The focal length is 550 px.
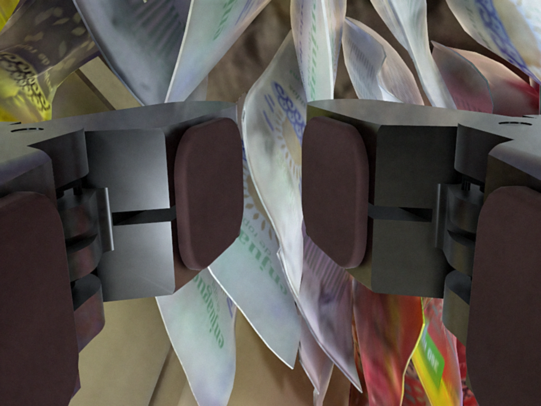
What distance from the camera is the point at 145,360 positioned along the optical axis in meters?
0.33

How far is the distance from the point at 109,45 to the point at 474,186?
0.539ft

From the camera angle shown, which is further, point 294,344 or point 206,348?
point 206,348

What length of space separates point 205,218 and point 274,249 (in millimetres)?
198

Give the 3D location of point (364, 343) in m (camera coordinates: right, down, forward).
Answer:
(0.055, 0.082, 0.318)

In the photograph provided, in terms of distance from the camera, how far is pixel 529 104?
0.27 metres

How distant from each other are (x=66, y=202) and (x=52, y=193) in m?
0.02

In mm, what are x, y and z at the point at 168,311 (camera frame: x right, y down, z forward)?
(-52, 56, 282)

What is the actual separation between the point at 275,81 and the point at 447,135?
21.8 cm

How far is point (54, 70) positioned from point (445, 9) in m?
0.24

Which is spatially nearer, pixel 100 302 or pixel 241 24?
pixel 100 302

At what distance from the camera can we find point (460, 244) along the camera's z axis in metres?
0.09

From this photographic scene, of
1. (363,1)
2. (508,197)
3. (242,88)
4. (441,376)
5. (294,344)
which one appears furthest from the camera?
(242,88)

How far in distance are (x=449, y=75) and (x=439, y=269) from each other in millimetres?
251

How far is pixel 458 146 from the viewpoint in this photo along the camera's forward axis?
0.09m

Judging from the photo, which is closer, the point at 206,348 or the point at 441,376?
the point at 441,376

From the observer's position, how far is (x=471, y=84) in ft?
0.99

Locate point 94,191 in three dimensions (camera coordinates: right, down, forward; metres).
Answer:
(-0.031, -0.002, 0.097)

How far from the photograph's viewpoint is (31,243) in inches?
2.44

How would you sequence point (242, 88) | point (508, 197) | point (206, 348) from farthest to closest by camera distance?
1. point (242, 88)
2. point (206, 348)
3. point (508, 197)

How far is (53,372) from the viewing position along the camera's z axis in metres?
0.07

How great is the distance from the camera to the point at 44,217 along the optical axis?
6.5 centimetres

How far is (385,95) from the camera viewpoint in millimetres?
202
